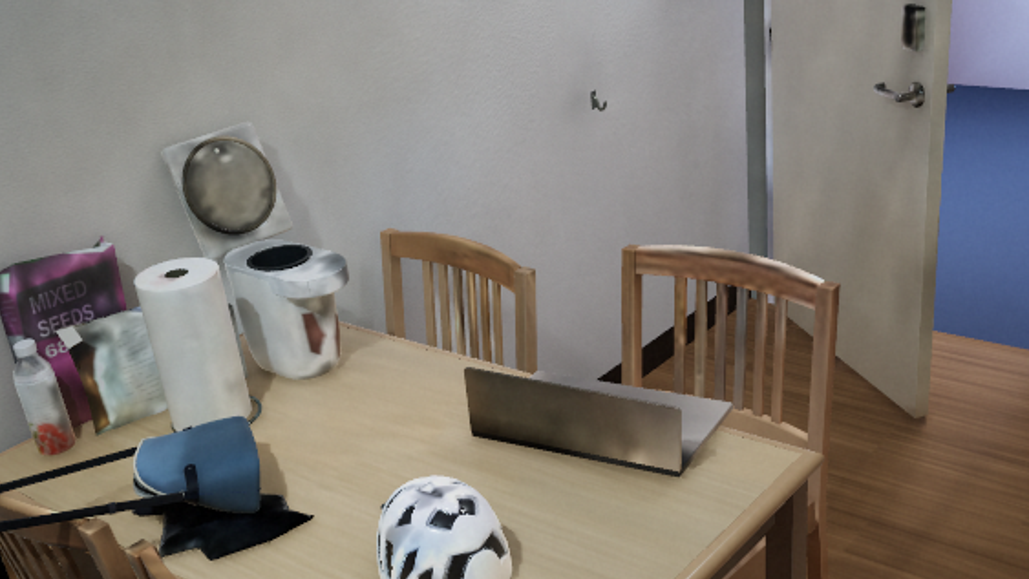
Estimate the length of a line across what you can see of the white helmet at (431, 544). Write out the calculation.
True size ≈ 18.1 cm
Opposite edges: (376, 544), (508, 544)
Size in the image = 508 - 376 = 132 px
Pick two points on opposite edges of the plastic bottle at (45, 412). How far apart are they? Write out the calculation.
True size ≈ 21.5 cm
Opposite edges: (22, 341), (59, 454)
Size in the image = √((59 - 22)² + (454 - 341)²) = 119 px
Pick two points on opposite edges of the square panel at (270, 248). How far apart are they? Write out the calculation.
True size ≈ 51.1 cm
Opposite edges: (214, 131), (329, 370)
Size in the image = √((329 - 214)² + (370 - 131)²) = 265 px
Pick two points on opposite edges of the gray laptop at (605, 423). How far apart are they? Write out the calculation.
True size ≈ 40.0 cm
Opposite edges: (467, 400), (707, 440)
Size in the image = √((707 - 467)² + (440 - 400)²) = 243 px
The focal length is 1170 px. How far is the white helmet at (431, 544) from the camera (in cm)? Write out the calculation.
Depth = focal length · true size / size in the image = 1170 · 18.1 / 132 = 160.4 cm
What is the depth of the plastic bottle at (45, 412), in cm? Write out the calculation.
Depth = focal length · true size / size in the image = 1170 · 21.5 / 119 = 211.4 cm
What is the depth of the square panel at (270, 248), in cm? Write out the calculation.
Depth = focal length · true size / size in the image = 1170 · 51.1 / 265 = 225.6 cm
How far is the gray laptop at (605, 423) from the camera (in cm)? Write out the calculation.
Depth = focal length · true size / size in the image = 1170 · 40.0 / 243 = 192.6 cm
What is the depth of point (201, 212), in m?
2.235
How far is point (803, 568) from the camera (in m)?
1.922
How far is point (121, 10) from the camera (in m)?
2.114
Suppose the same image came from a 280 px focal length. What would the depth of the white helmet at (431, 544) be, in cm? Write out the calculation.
Depth = focal length · true size / size in the image = 280 · 18.1 / 132 = 38.4 cm
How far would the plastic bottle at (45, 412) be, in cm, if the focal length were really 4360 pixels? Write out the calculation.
Depth = focal length · true size / size in the image = 4360 · 21.5 / 119 = 787.7 cm
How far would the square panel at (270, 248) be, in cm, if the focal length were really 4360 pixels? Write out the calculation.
Depth = focal length · true size / size in the image = 4360 · 51.1 / 265 = 840.7 cm
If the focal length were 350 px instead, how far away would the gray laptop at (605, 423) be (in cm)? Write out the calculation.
Depth = focal length · true size / size in the image = 350 · 40.0 / 243 = 57.6 cm
